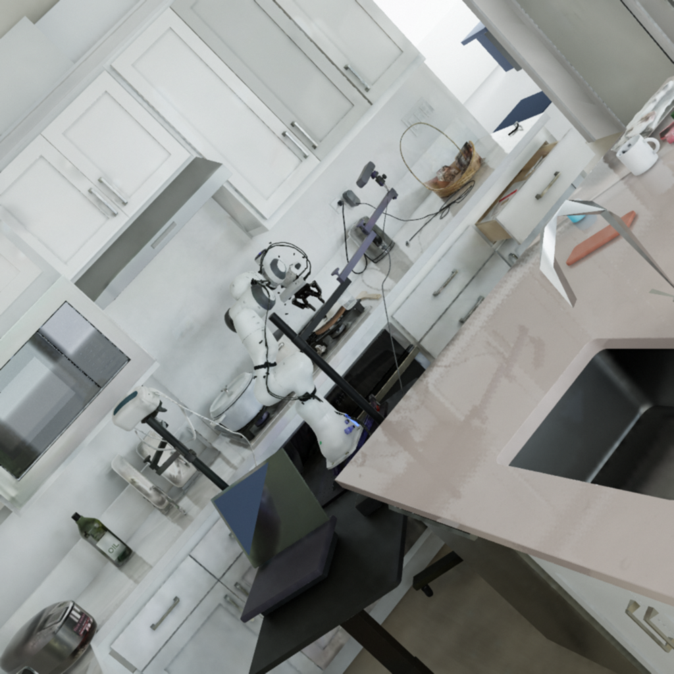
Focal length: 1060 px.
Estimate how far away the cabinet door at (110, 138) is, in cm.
416.2
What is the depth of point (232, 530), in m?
3.584
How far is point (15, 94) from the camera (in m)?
4.203
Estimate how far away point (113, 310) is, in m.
4.596
